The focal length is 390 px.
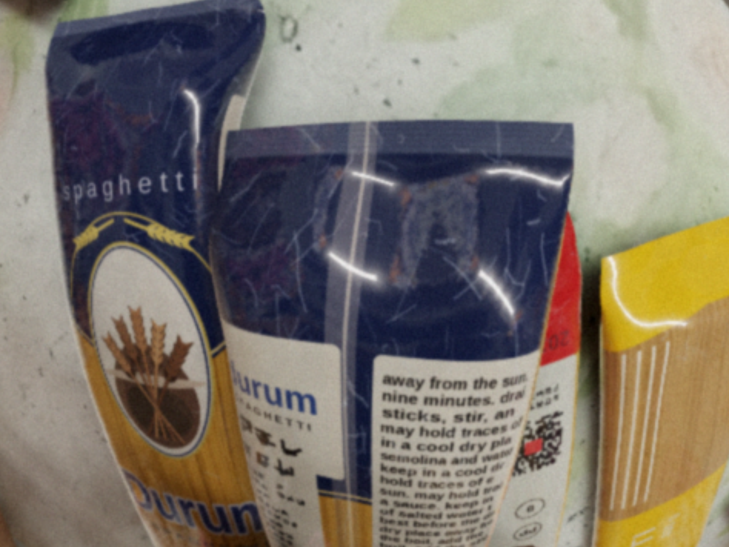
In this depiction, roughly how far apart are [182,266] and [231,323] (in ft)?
0.06

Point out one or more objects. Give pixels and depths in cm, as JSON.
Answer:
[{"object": "yellow pasta bag", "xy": [700, 357], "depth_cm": 10.2}]

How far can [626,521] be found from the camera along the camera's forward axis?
12.6cm

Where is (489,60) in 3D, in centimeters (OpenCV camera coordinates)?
(3.6, -6.3, 9.9)

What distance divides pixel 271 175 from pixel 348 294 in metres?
0.03

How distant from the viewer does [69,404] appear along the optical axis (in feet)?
0.45

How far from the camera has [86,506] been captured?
15.5cm

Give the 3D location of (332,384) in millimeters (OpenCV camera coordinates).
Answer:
(-7, 23, 77)

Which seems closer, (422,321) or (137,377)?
(422,321)

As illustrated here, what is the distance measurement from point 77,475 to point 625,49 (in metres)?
0.30

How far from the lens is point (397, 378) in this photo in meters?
0.07

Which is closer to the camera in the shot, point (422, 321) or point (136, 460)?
point (422, 321)

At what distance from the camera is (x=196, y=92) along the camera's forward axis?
0.08 metres

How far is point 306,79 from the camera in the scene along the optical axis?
10.2 centimetres

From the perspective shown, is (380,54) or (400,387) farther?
(380,54)

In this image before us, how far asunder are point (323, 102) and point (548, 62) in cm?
6.8

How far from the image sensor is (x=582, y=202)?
0.355ft

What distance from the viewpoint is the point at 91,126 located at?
0.08 metres
